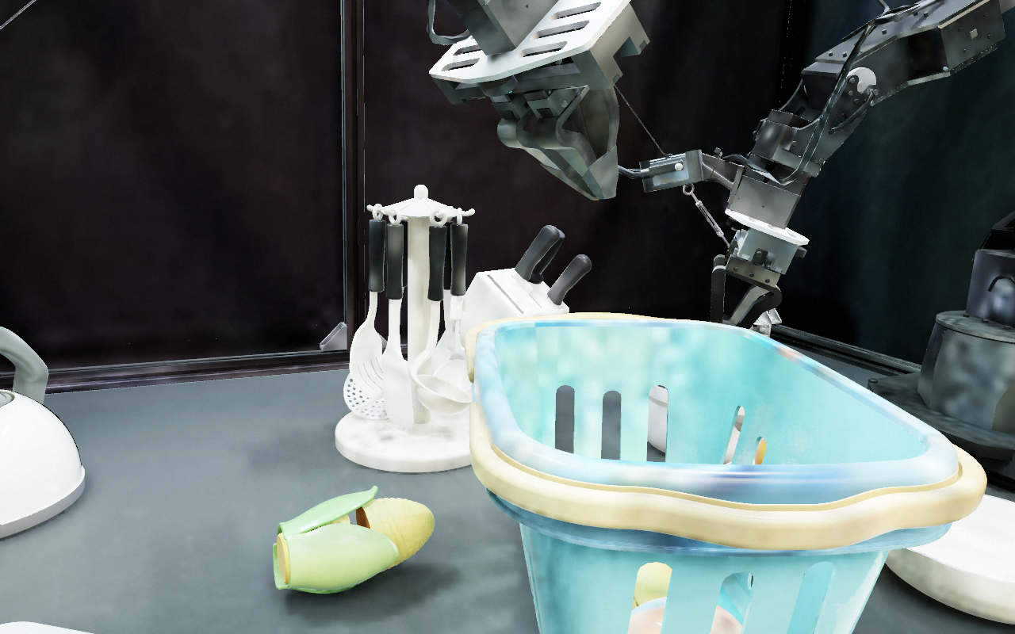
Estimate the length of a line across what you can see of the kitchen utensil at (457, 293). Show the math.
Real size ≈ 11.6 cm
Edge pixels: (456, 351), (459, 207)
Apparent size = √((459 − 456)² + (351 − 207)²) = 144 px
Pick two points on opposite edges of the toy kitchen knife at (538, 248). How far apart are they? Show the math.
Real size ≈ 6.4 cm
Edge pixels: (520, 285), (551, 225)
Apparent size = √((551 − 520)² + (285 − 225)²) = 68 px
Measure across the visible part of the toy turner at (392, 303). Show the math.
Real size ≈ 16.2 cm
Edge pixels: (388, 223), (399, 425)
Apparent size = √((399 − 388)² + (425 − 223)²) = 202 px
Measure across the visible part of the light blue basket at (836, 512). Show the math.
Real size ≈ 18.2 cm
Edge pixels: (475, 473), (984, 473)
Apparent size = 984 − 475 = 509 px
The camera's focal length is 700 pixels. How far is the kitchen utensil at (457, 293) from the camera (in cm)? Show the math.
Distance from the camera = focal length × real size / apparent size = 700 × 11.6 / 144 = 56.4 cm
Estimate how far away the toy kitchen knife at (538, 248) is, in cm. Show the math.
Distance from the camera = focal length × real size / apparent size = 700 × 6.4 / 68 = 65.9 cm
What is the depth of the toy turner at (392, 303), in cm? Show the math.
Distance from the camera = focal length × real size / apparent size = 700 × 16.2 / 202 = 56.1 cm
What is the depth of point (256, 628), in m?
0.346
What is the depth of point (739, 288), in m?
1.029
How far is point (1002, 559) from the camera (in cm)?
42.8
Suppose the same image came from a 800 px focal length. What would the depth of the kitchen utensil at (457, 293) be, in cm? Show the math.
Distance from the camera = focal length × real size / apparent size = 800 × 11.6 / 144 = 64.4 cm
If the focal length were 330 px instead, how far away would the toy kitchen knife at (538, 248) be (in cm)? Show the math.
Distance from the camera = focal length × real size / apparent size = 330 × 6.4 / 68 = 31.1 cm
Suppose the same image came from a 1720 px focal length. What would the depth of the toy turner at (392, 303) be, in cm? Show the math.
Distance from the camera = focal length × real size / apparent size = 1720 × 16.2 / 202 = 137.9 cm
